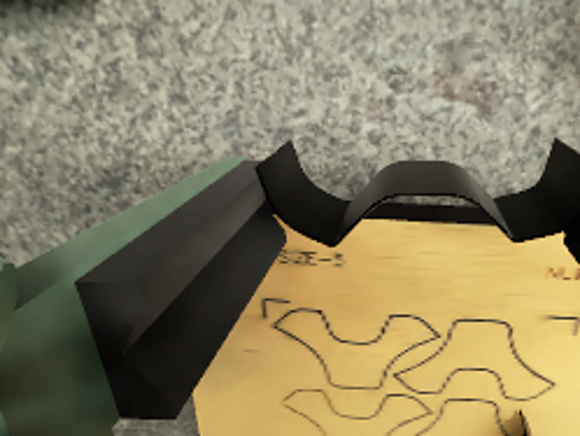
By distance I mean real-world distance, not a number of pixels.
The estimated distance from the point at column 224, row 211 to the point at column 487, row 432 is 0.174 metres.
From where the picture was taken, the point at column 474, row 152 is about 0.140 metres away.
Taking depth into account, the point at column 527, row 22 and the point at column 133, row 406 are 0.147 metres apart.
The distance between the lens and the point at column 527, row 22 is 0.116 metres.
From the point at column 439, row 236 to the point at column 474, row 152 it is 0.036 metres.
